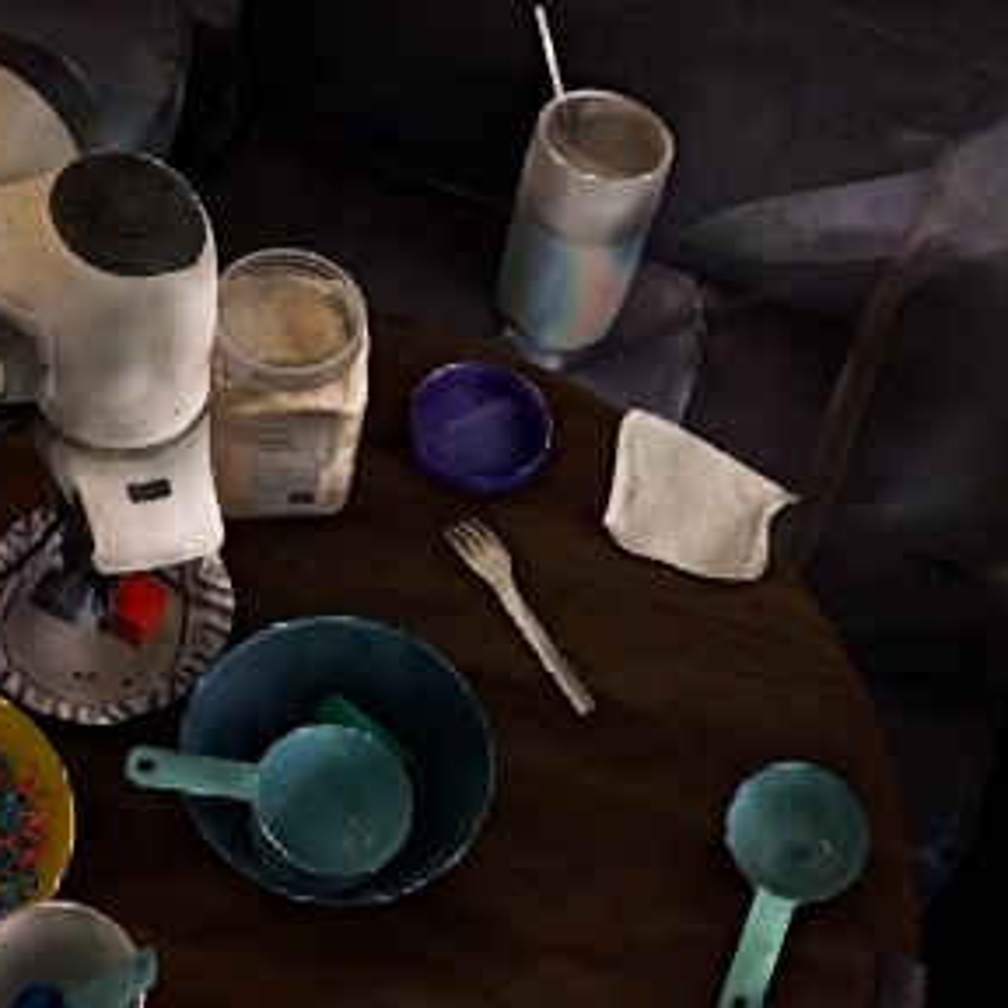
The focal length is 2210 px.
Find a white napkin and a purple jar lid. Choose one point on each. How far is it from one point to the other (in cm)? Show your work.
White napkin: at (670, 498), depth ≈ 141.4 cm
Purple jar lid: at (484, 446), depth ≈ 142.7 cm
Gap in the image plane ≈ 12.3 cm
Depth gap = 142.7 − 141.4 = 1.3 cm
Distance = √(gap in the image plane² + depth gap²) = √(12.3² + 1.3²) = 12.4 cm
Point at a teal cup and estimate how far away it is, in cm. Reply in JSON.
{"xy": [351, 810], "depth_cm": 127.0}
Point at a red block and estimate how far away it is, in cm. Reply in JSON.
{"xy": [134, 607], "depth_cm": 126.0}
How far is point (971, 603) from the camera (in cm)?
186.3
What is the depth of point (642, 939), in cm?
125.7
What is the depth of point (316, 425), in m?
1.295
